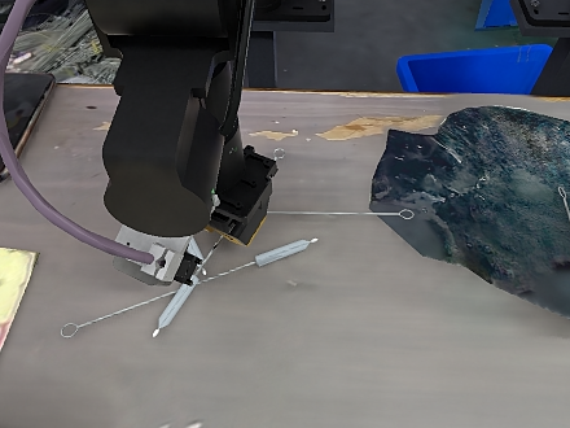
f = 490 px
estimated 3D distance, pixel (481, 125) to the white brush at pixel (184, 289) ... 14.7 in
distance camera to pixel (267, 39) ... 27.0 in
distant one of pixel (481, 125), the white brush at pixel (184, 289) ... pixel (481, 125)
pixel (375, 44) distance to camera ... 66.6 in
